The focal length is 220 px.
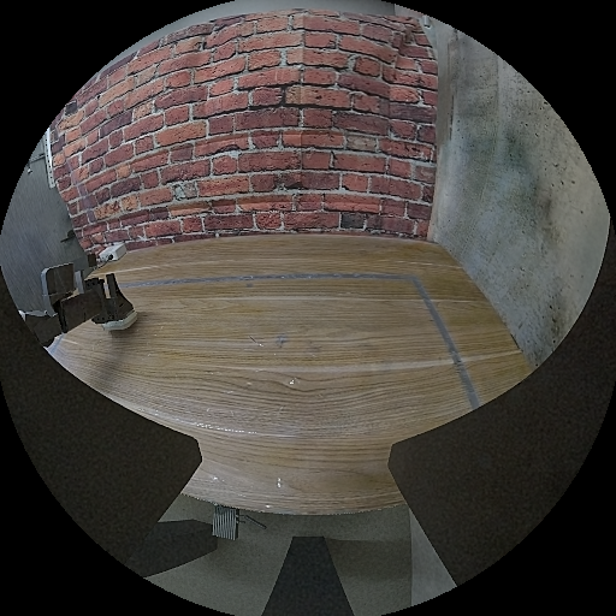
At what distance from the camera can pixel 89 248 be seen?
66.5 cm

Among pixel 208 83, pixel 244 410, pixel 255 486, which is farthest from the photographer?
pixel 208 83

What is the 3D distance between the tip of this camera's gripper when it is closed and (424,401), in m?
0.302

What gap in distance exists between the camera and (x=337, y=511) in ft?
0.586

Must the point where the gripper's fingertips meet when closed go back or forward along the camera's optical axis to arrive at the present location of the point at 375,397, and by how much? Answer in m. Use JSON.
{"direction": "forward", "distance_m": 0.232}

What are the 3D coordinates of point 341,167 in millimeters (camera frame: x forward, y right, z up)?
(588, 105, 444)

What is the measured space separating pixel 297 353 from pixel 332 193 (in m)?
0.540

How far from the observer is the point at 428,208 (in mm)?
635

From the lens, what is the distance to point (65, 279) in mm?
201

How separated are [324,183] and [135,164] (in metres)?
0.691

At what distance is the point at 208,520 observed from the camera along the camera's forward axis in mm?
614

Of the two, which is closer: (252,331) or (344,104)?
(252,331)

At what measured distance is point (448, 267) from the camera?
0.578m

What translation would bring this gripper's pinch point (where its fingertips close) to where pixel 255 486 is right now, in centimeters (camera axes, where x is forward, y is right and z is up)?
(13.7, -6.0, -16.7)

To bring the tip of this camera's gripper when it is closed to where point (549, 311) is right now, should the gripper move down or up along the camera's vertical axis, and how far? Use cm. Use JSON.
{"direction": "up", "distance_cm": 4.9}

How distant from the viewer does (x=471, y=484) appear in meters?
0.024

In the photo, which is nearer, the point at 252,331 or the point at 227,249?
the point at 252,331

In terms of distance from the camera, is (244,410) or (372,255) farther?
(372,255)

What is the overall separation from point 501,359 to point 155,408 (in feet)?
2.169

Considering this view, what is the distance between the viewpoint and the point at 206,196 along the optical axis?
1.979 feet

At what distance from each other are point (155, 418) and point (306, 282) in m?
0.420

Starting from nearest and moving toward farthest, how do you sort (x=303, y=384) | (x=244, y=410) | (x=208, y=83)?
1. (x=244, y=410)
2. (x=303, y=384)
3. (x=208, y=83)

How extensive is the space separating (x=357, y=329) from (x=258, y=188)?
52.9 cm

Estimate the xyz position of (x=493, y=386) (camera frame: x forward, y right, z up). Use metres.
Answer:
(0.283, 0.346, -0.147)

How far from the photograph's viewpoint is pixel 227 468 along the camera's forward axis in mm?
217

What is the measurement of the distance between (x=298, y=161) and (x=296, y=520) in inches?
56.14

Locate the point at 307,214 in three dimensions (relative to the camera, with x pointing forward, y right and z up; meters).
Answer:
(0.678, -0.002, 0.309)
